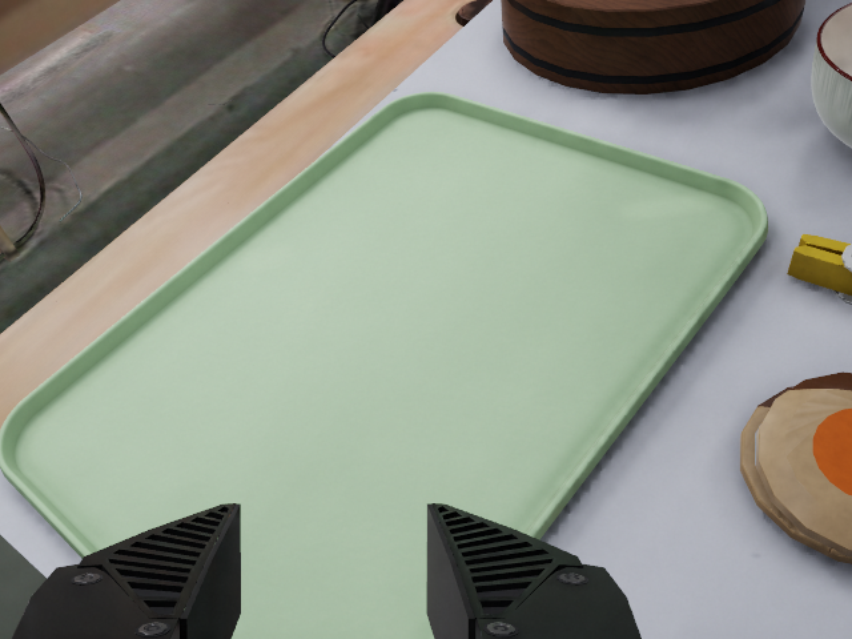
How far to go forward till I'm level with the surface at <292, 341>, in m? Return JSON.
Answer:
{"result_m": 0.248}
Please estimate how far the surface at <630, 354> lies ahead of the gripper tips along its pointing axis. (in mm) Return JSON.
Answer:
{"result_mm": 198}
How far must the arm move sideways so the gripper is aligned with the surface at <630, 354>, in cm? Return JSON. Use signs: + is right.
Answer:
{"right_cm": 14.2}
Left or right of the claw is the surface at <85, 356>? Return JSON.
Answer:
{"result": "left"}
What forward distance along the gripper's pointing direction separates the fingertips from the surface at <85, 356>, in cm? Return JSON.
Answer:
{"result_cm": 25.9}
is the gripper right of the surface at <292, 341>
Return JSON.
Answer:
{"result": true}
